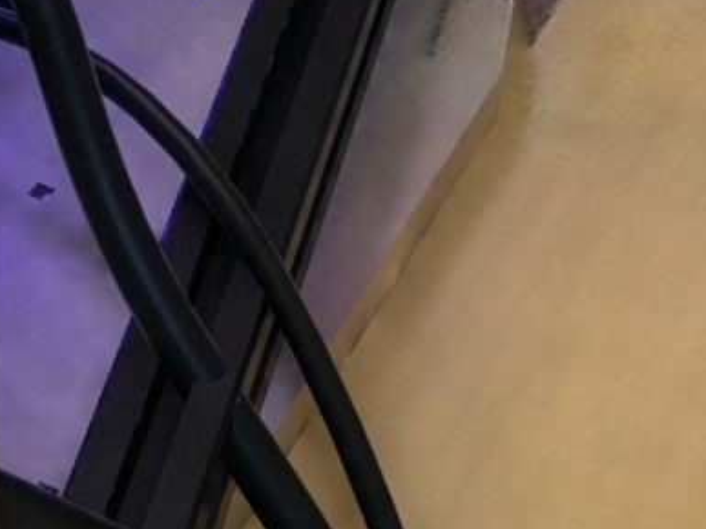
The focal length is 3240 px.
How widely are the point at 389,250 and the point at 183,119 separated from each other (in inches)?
2.39

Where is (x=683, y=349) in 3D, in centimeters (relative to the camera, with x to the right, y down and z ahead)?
(6.8, 1.7, 66.5)

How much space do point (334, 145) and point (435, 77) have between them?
1.69 inches

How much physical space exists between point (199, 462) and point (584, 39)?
0.665ft

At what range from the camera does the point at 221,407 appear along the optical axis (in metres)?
0.593

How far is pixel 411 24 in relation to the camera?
0.727m

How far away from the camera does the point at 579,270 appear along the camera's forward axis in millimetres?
683

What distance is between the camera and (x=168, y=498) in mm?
575

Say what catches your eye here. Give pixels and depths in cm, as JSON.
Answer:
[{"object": "black cord", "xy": [347, 436], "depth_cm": 60.2}]

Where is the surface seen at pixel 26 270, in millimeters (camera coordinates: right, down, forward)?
(-66, 1, 658)

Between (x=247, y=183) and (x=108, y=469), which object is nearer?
(x=108, y=469)

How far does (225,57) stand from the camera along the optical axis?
0.715 meters

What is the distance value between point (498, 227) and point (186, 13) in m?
0.090

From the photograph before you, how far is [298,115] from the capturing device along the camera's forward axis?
25.97 inches

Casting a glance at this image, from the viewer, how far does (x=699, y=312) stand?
674 millimetres

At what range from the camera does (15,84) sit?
27.77 inches
